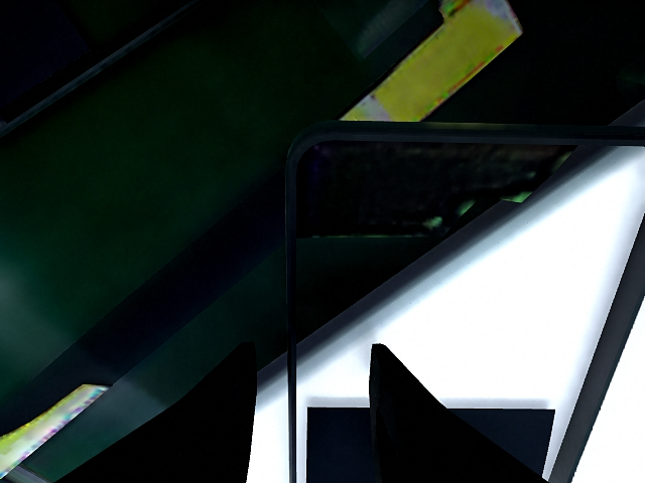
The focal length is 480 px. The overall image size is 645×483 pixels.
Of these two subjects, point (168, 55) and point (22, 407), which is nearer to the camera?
point (168, 55)

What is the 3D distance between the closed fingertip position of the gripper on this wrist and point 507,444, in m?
0.058

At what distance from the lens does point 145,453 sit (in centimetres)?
6.3

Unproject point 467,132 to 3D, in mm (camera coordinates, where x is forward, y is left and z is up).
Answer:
(86, -26, 20)

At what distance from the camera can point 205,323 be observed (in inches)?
9.46

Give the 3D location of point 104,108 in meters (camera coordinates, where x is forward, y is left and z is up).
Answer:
(0.192, 0.087, 0.053)

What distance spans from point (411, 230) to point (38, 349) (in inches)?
9.06

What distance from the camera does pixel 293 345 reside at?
0.107 m

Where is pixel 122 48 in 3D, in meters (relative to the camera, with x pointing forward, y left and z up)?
(0.174, 0.073, 0.070)

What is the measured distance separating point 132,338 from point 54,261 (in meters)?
0.053

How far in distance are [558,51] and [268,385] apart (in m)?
0.164

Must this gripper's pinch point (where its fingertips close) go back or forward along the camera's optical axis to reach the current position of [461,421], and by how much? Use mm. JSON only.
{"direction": "back", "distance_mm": 43}

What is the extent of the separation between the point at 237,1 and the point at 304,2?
25 millimetres

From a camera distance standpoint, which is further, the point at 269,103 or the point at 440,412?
the point at 269,103

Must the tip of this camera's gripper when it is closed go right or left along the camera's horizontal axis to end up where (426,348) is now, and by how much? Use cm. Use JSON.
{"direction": "right", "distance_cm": 2.8}

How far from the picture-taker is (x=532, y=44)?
0.183 m

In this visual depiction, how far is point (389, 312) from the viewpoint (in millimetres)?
115

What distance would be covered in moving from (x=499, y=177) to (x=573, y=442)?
8.1 centimetres

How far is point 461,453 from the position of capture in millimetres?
64

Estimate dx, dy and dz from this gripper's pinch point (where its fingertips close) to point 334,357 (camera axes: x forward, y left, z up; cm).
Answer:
(0.4, -0.5, 0.0)

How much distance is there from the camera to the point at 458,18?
0.585ft

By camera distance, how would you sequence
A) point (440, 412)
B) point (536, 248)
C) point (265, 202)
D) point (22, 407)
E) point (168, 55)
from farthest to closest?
point (22, 407), point (265, 202), point (168, 55), point (536, 248), point (440, 412)

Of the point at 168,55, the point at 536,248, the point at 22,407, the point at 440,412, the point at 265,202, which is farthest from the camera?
the point at 22,407

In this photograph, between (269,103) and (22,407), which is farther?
(22,407)

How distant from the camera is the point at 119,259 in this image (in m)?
0.223

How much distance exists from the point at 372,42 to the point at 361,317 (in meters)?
0.114

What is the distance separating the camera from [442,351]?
0.390ft
